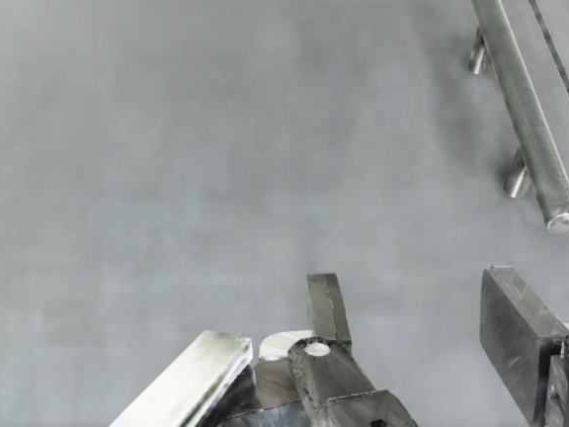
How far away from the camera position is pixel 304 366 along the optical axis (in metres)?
0.115

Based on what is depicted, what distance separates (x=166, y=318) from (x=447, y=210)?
11.8 cm

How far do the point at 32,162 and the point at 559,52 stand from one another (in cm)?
25.3

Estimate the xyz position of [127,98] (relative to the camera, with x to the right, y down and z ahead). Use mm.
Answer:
(-74, -55, 304)

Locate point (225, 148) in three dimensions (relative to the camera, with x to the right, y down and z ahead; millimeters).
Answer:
(-26, -28, 282)

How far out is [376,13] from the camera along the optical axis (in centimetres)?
34.0

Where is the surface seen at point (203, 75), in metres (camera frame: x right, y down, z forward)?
(-0.039, -0.067, 0.312)

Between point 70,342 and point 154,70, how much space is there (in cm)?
14.7

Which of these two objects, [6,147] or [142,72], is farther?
[142,72]

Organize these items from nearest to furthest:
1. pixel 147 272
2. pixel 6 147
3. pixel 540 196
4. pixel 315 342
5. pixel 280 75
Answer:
pixel 315 342 < pixel 540 196 < pixel 147 272 < pixel 6 147 < pixel 280 75

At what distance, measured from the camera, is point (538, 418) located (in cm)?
13.5

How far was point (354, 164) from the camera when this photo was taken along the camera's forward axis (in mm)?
274

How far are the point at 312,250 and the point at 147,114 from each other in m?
0.108

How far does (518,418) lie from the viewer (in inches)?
8.07

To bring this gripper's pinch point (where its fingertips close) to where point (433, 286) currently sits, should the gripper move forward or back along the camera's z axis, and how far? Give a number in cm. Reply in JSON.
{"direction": "forward", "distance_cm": 6.7}

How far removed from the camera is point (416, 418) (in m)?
0.206

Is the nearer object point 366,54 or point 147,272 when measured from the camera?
point 147,272

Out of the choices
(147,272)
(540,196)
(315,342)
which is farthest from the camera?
(147,272)

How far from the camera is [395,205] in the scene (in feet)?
0.852

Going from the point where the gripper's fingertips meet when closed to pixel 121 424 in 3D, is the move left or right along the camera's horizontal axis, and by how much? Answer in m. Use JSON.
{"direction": "left", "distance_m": 0.056}

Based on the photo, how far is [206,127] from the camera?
0.953ft

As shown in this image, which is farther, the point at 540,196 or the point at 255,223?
the point at 255,223

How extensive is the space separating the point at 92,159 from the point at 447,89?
16.6cm

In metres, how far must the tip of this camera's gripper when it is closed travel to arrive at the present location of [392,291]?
0.067

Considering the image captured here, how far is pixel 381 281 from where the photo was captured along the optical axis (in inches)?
9.36

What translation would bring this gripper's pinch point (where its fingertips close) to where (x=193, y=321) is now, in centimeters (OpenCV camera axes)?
(-6.5, 1.5, 6.0)
